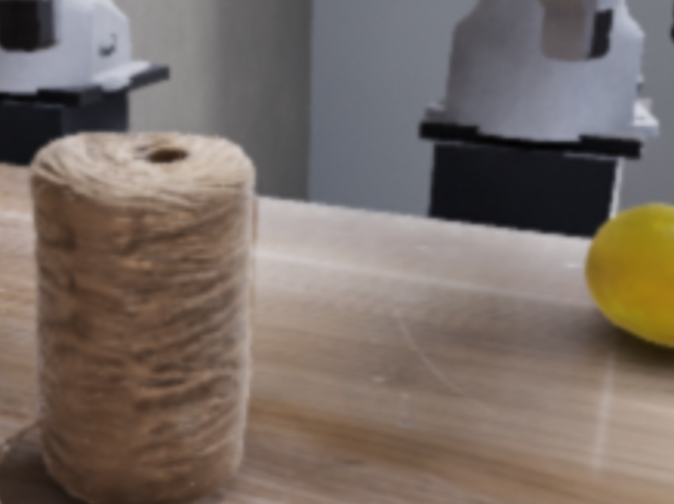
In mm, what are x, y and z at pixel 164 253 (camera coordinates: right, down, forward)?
(-49, 1, 289)

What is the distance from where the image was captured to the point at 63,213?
0.287 meters

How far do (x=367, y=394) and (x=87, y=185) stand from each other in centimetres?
16.8

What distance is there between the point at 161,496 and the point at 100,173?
0.103m

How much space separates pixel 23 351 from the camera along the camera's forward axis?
0.425 meters

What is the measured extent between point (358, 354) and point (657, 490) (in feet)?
0.434

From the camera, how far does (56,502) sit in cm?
31.9

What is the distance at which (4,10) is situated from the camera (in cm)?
33.1

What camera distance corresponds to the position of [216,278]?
302 millimetres

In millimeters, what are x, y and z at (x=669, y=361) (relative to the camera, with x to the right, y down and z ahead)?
(136, 45, 464)

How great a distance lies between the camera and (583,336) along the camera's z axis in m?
0.484

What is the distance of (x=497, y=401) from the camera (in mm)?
414

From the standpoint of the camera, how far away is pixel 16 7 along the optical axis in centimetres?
33.1

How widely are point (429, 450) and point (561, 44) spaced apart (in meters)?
0.148
